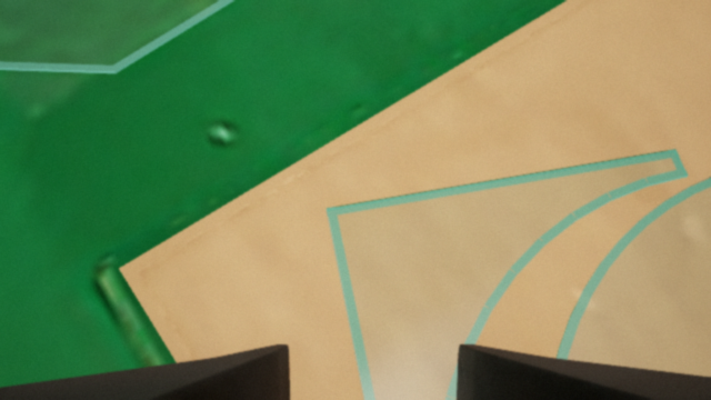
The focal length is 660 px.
Which of the point at (x=328, y=372) and the point at (x=648, y=143) is at the greater distance from the camera?
The point at (x=648, y=143)

The point at (x=248, y=207) to the point at (x=533, y=373), how far?
11.3cm

Which has the larger depth value, the point at (x=491, y=46) or the point at (x=533, y=373)?
The point at (x=491, y=46)

Camera distance of the point at (x=489, y=165)?
18.4cm

